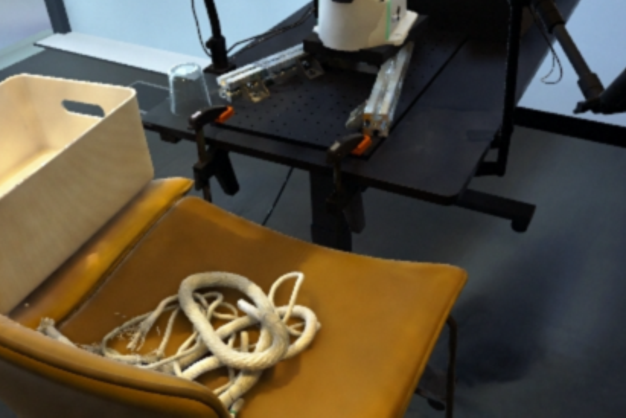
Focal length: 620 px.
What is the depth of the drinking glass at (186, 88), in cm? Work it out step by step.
Actual size ≈ 6.9 cm
Edges: (169, 93), (205, 84)
Size in pixels = √((205 − 169)² + (93 − 84)²) = 37 px
Distance from the camera = focal length × actual size ÷ size in pixels = 620 × 6.9 ÷ 37 = 115.6 cm
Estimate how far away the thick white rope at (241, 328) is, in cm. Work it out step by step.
Actual size ≈ 9.1 cm
Edges: (205, 343), (276, 314)
Size in pixels = √((276 − 205)² + (343 − 314)²) = 77 px
Distance from the camera = focal length × actual size ÷ size in pixels = 620 × 9.1 ÷ 77 = 73.3 cm
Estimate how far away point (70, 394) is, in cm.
42.2
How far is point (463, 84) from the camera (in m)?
1.147
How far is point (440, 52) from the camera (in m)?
1.246
